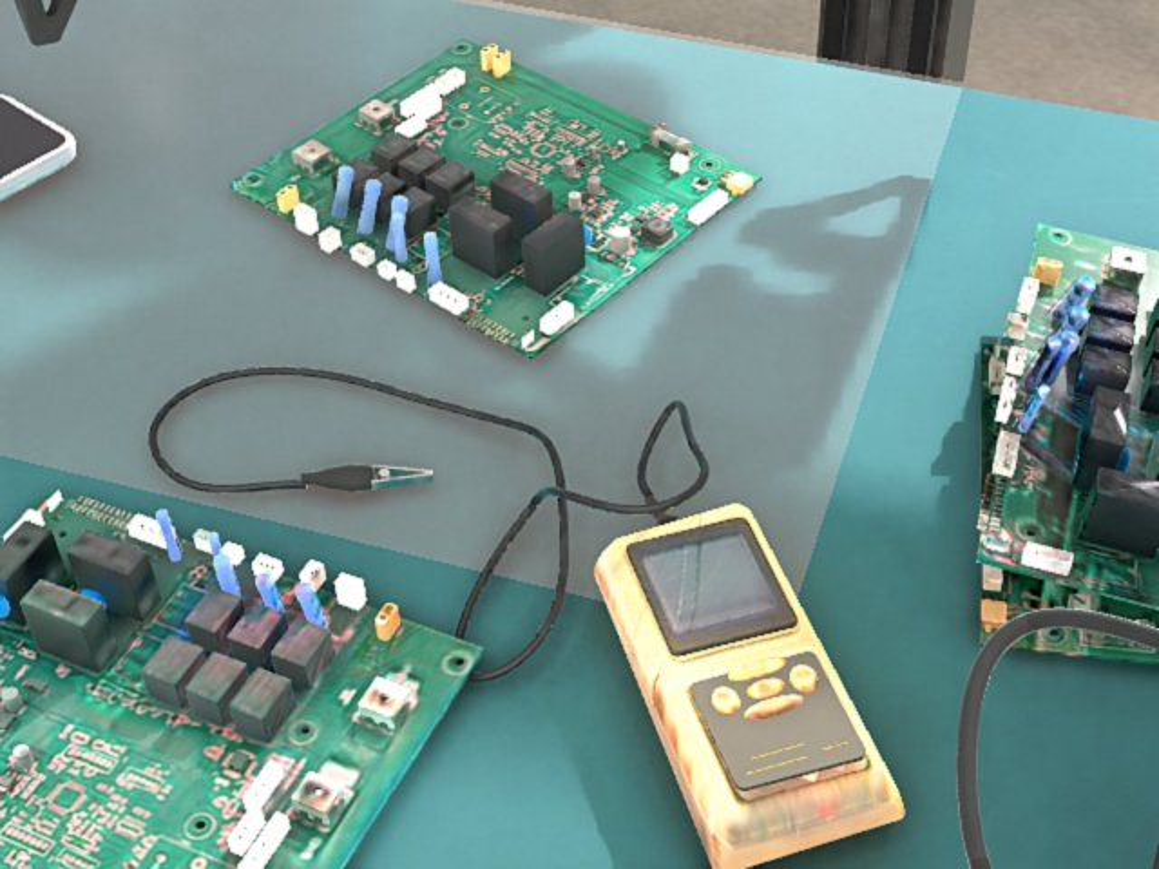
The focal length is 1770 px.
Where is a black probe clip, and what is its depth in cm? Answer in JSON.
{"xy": [363, 475], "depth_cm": 72.5}
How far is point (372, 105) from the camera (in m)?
0.91
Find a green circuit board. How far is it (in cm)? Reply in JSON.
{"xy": [469, 212], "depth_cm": 81.0}
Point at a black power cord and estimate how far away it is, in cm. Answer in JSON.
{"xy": [1007, 638], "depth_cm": 45.4}
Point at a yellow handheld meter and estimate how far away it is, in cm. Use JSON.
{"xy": [747, 786], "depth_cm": 58.3}
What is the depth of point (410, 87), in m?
0.94
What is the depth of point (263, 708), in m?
0.63
